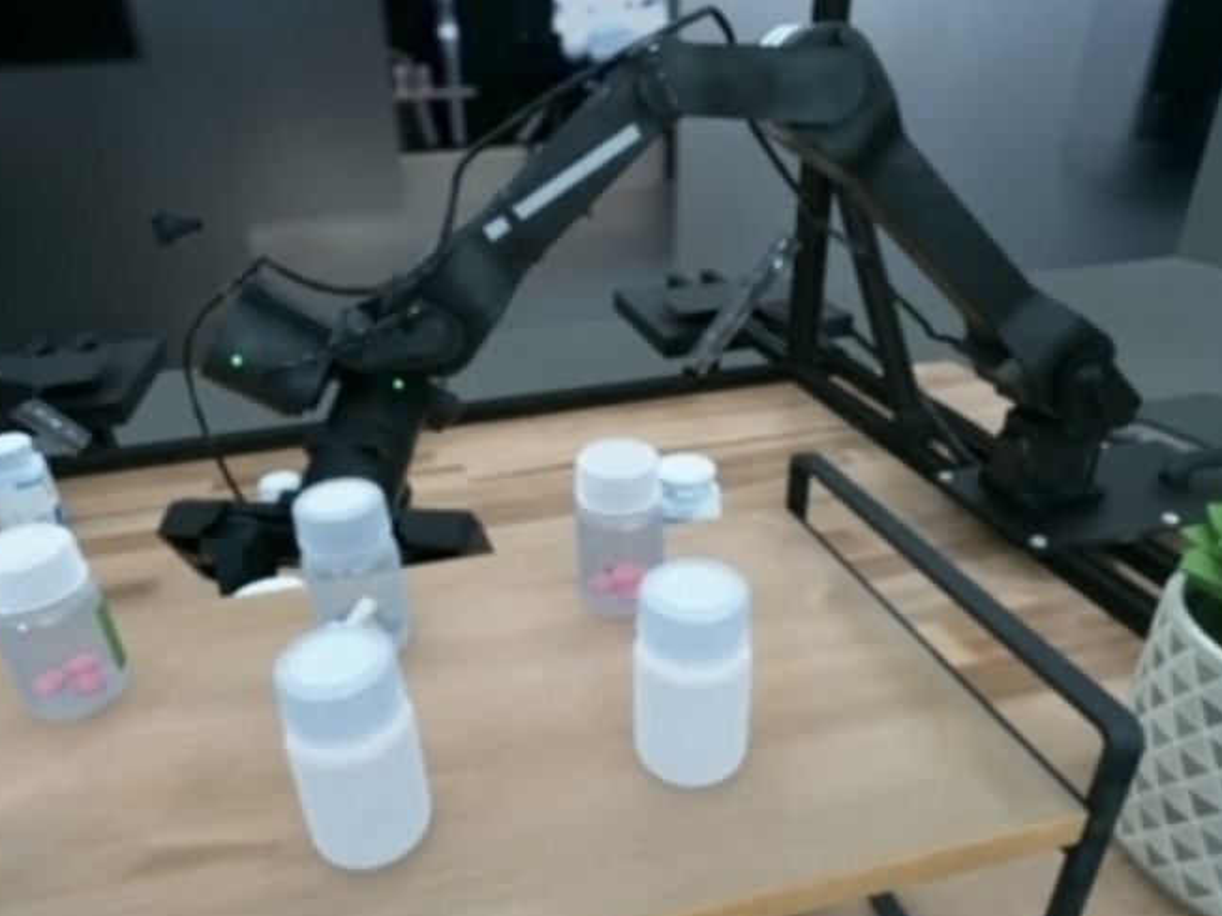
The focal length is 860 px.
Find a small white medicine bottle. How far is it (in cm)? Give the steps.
Position in the image: (672, 701)
Edges: (634, 712), (746, 714)
Span in pixels = √((746 - 634)² + (714 - 712)²) = 112 px
True span ≈ 3.3 cm
Distance = focal length · true span / span in pixels = 860 · 3.3 / 112 = 25.3 cm
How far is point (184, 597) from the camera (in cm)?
63.7
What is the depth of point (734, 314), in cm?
90.5
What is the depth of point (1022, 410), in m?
0.627
